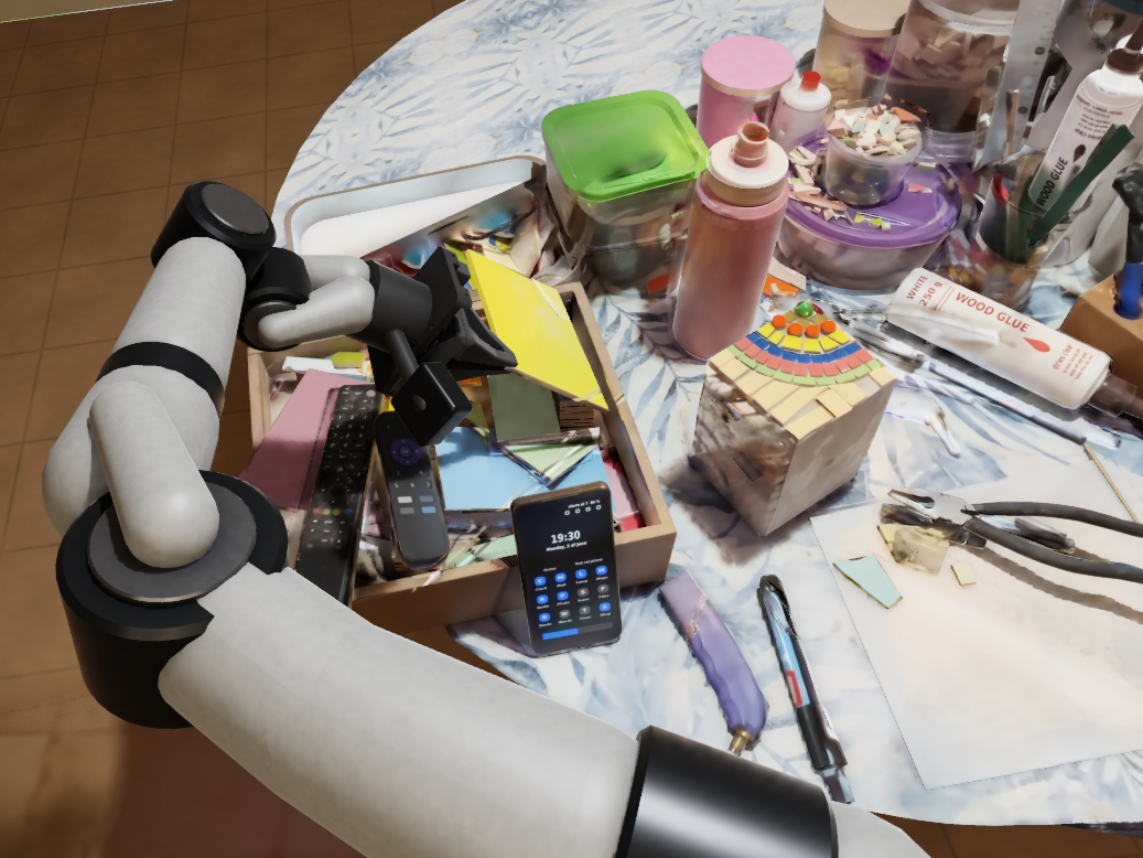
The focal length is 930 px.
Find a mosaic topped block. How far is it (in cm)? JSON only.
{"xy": [813, 417], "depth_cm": 70.5}
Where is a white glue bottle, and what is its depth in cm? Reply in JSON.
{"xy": [1015, 334], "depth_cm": 86.0}
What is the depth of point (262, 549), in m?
0.37
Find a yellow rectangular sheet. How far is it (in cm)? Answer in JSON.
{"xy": [542, 343], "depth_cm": 79.4}
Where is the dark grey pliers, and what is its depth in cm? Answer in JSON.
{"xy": [947, 503], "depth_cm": 79.0}
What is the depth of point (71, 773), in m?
1.51
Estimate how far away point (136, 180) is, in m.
2.41
